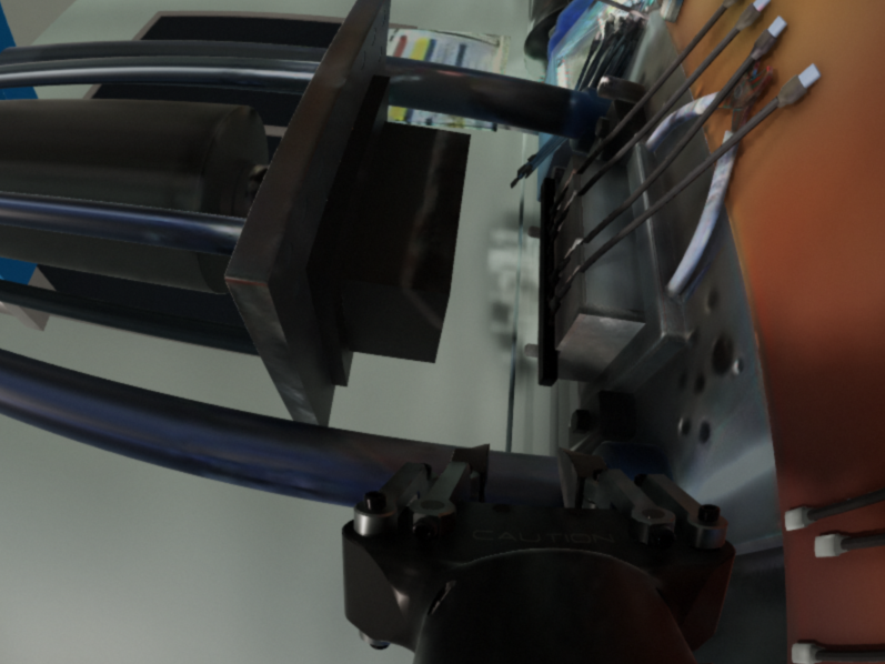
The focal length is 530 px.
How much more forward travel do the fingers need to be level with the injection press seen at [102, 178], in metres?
0.049
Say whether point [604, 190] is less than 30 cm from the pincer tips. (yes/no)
yes
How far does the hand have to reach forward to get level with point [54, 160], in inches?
1.6
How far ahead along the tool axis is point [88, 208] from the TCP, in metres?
0.015
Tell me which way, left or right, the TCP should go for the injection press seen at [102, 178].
left
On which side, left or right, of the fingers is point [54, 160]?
left
